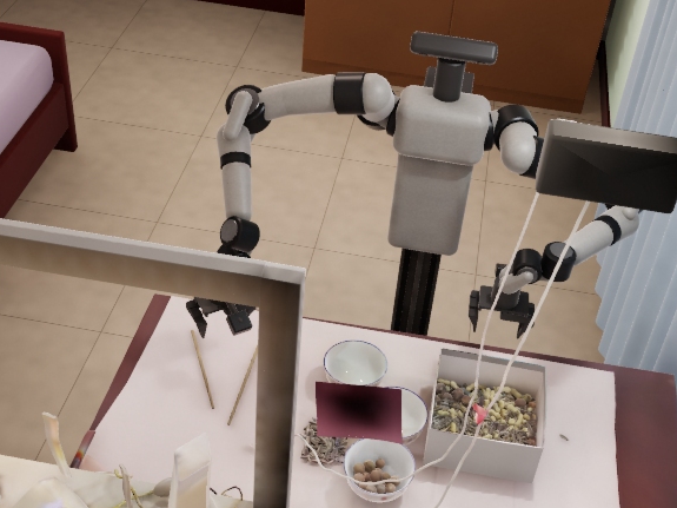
Prompt: Which has the larger depth value, the spot at pixel (256, 184) or the spot at pixel (247, 246)?
[A] the spot at pixel (256, 184)
[B] the spot at pixel (247, 246)
Response: A

Prompt: Please tell me the depth of the spot at pixel (6, 329) as seen from the camera.
[A] 1.69 meters
[B] 3.31 meters
Response: B

Prompt: Which is at a greater distance from the camera, the spot at pixel (66, 222) or the spot at pixel (99, 374)?
[A] the spot at pixel (99, 374)
[B] the spot at pixel (66, 222)
Response: B

Prompt: Let me know how far beyond the spot at pixel (188, 370) the spot at pixel (12, 57) sits along the viewing direction.
[A] 1.48 meters
[B] 0.73 meters
[C] 6.07 meters
[D] 3.00 meters
Response: A

